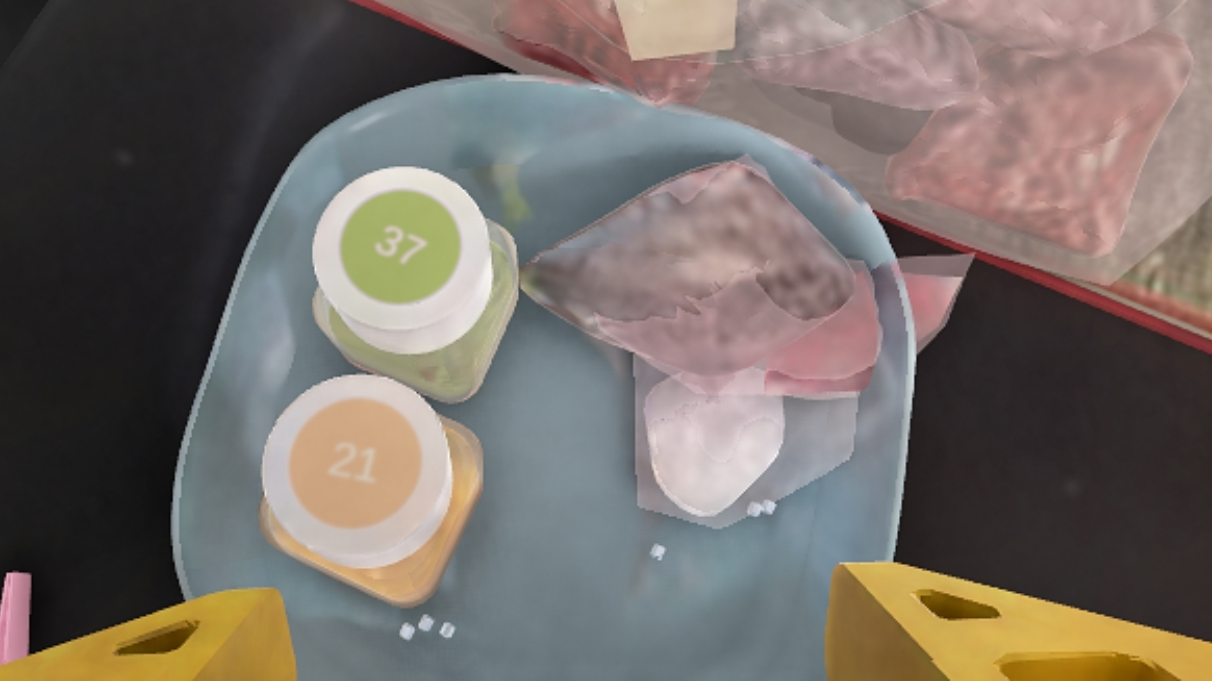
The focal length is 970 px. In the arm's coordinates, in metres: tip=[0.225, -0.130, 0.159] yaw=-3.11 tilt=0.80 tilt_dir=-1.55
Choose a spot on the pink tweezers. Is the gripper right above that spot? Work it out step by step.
Pink tweezers: pixel (15, 636)
Spot straight below the gripper: (554, 623)
Error right in the image ≈ -0.106 m
Error up in the image ≈ 0.002 m
Image right, in the arm's axes = (cos(yaw), sin(yaw)) = (cos(-3.11), sin(-3.11)) = (-1.000, -0.032)
Image up, in the arm's axes = (-sin(yaw), cos(yaw)) = (0.032, -1.000)
Move = error right × image right + error up × image up = -0.106 × (-1.000, -0.032) + 0.002 × (0.032, -1.000) = (0.106, 0.001) m
Goal = tip + move = (0.225, -0.130) + (0.106, 0.001) = (0.331, -0.129) m
Distance to move = √(0.106² + 0.001²) = 0.106 m
Lined up (within 0.02 m)? 0.106 ≥ 0.02, so no
